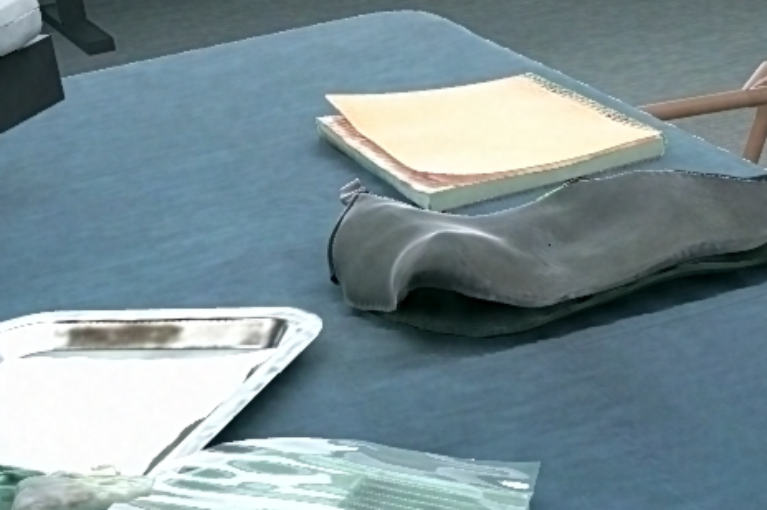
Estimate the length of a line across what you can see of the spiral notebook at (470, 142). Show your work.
True size ≈ 18.7 cm
Opposite edges: (347, 157), (644, 123)
Apparent size = sqrt((644 - 347)^2 + (157 - 123)^2) = 299 px
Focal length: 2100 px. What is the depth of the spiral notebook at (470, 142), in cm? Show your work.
Distance from the camera = focal length * true size / apparent size = 2100 * 18.7 / 299 = 131.3 cm
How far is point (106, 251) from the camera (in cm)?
119.4
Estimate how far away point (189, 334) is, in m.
1.02
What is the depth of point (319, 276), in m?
1.11
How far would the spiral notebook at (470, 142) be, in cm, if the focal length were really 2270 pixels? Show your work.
Distance from the camera = focal length * true size / apparent size = 2270 * 18.7 / 299 = 142.0 cm
